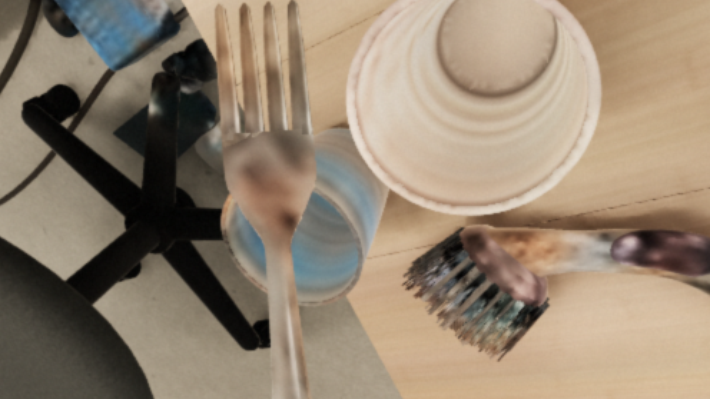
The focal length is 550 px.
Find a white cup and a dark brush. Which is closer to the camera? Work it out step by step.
White cup: at (485, 140), depth ≈ 25.5 cm
Dark brush: at (516, 268), depth ≈ 29.3 cm
Comparison: 25.5 < 29.3
Closer to the camera: white cup
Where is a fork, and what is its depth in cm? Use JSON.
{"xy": [284, 178], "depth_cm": 14.7}
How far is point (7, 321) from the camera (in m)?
0.52
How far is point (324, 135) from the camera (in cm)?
32.6
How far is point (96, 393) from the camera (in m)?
0.53
